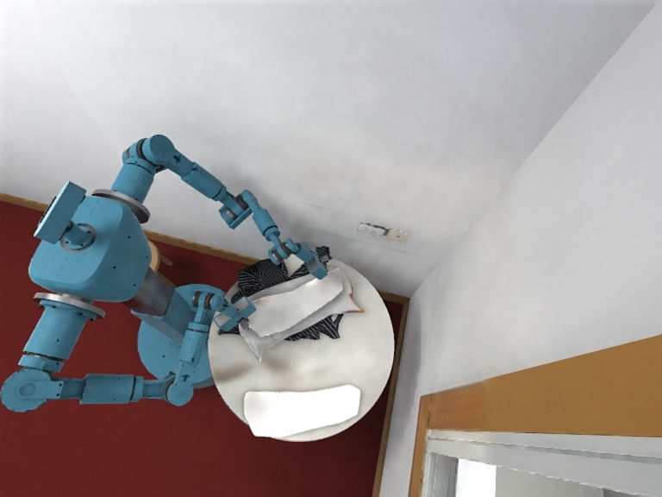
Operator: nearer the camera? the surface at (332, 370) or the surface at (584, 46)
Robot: Depth-wise, of the surface at (332, 370) and the surface at (584, 46), the nearer is the surface at (584, 46).
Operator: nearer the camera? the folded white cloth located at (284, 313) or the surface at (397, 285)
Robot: Depth-wise, of the folded white cloth located at (284, 313) and the surface at (397, 285), the nearer is the folded white cloth located at (284, 313).
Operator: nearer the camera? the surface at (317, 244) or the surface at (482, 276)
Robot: Depth-wise, of the surface at (317, 244) and the surface at (482, 276), the nearer is the surface at (482, 276).
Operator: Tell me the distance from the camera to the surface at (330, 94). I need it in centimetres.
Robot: The surface at (330, 94) has a depth from the camera of 110 centimetres.
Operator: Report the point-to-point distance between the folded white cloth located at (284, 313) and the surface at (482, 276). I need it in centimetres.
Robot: Between the folded white cloth located at (284, 313) and the surface at (482, 276), the distance is 80 centimetres.
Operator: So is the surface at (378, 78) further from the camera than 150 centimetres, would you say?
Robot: No.
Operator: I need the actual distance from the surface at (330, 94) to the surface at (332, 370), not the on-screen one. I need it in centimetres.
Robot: The surface at (330, 94) and the surface at (332, 370) sit about 107 centimetres from each other.
